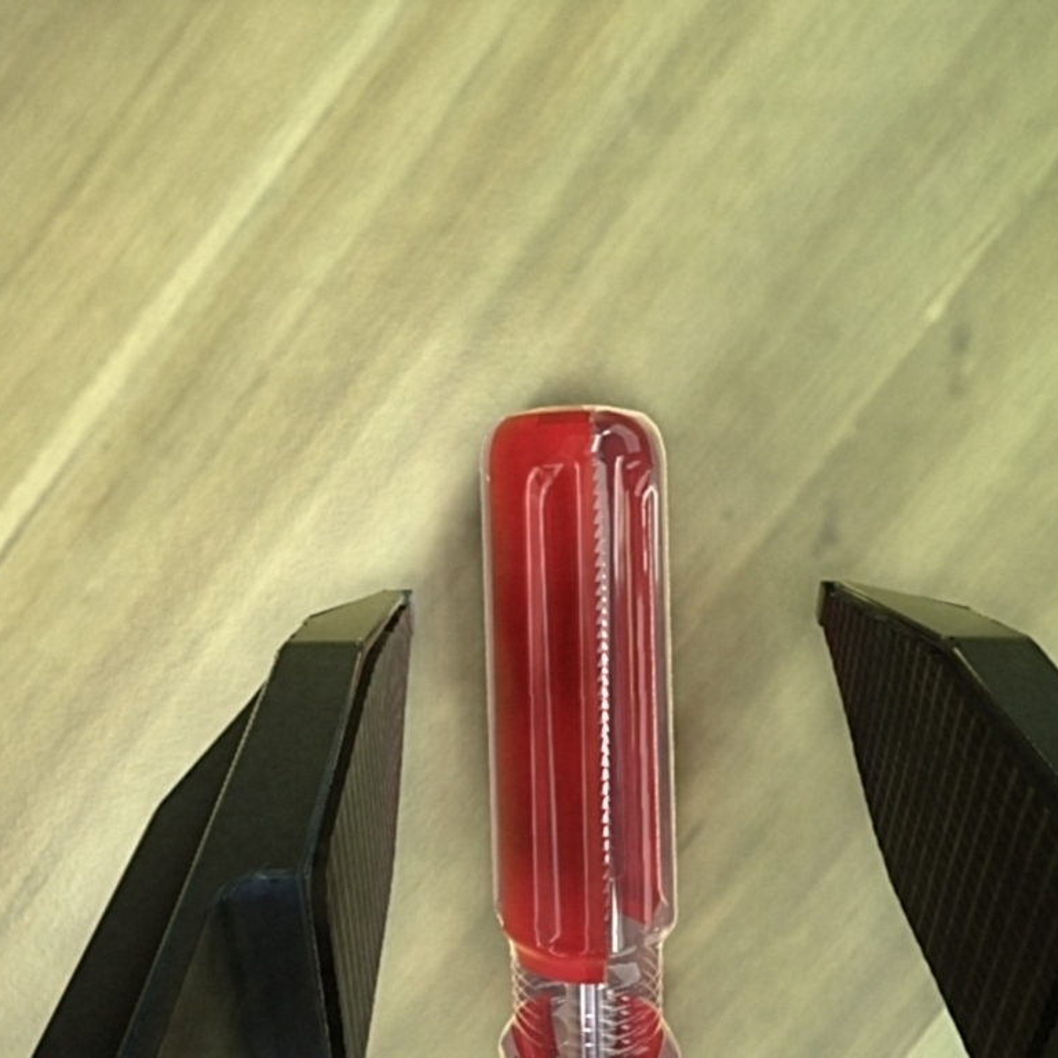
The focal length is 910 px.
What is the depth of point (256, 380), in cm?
12.2
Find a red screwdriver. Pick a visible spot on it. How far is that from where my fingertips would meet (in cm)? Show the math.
Where the fingertips would meet: pixel (605, 604), depth ≈ 10.8 cm
Red screwdriver: pixel (583, 736), depth ≈ 10.0 cm
Ahead = object depth − fingertip depth = 10.0 − 10.8 = -0.8 cm
Right of the fingertips ≈ -0.3 cm
Down from the fingertips ≈ 1.4 cm
Total distance = √(ahead² + right² + down²) = √((-0.8)² + (-0.3)² + 1.4²) = 1.6 cm
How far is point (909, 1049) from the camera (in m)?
0.124
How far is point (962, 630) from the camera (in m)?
0.079
